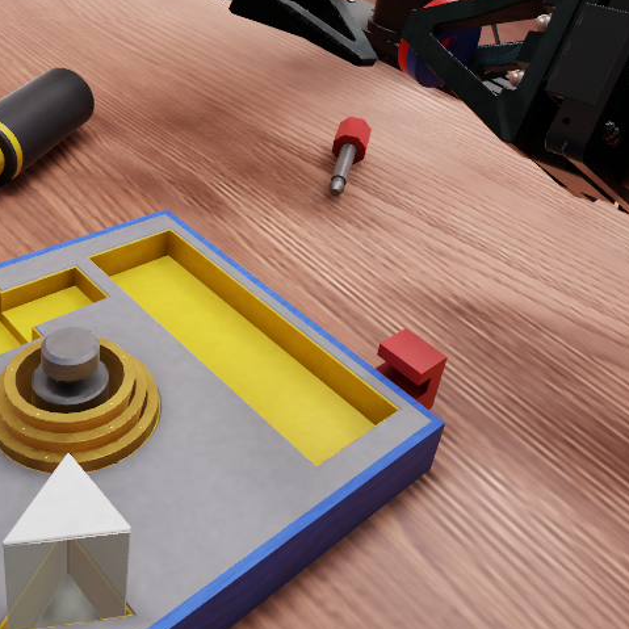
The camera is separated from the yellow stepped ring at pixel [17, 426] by 26.7 centimeters.
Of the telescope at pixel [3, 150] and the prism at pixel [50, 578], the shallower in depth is the prism.
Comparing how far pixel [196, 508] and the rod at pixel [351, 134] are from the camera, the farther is the rod at pixel [351, 134].
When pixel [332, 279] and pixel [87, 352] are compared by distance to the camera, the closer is pixel [87, 352].
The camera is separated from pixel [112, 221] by 43.5 centimeters.
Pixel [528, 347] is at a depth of 40.4 centimeters.
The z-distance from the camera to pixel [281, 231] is 45.2 centimeters.
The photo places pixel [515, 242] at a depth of 48.3 centimeters.
